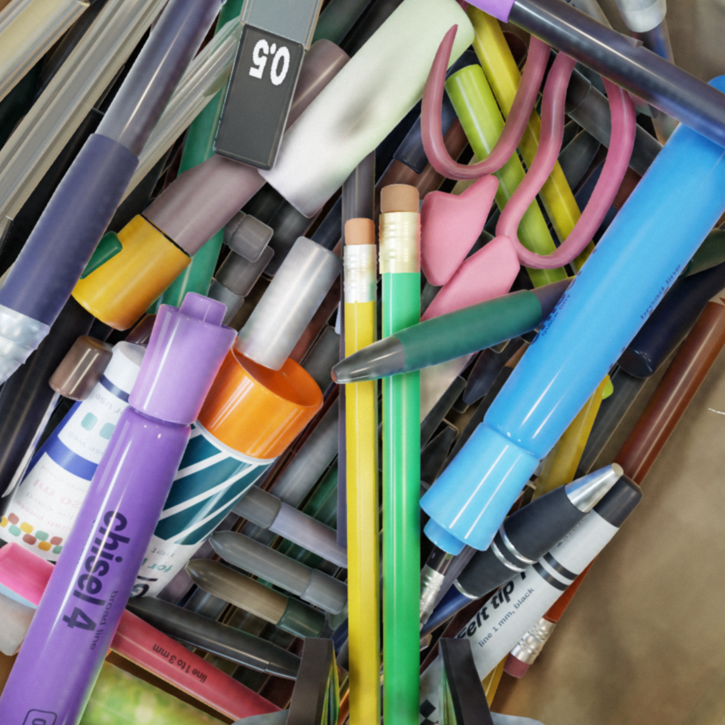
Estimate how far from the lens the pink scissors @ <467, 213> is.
About 5.9 inches.
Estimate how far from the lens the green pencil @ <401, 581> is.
About 5.9 inches.
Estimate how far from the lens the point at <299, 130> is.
About 5.8 inches.
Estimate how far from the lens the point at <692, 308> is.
About 6.7 inches.
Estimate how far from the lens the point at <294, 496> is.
About 7.0 inches.
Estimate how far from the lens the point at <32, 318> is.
About 4.6 inches.
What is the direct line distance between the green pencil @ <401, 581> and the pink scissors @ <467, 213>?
About 3.4 inches.
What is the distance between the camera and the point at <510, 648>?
About 6.3 inches.
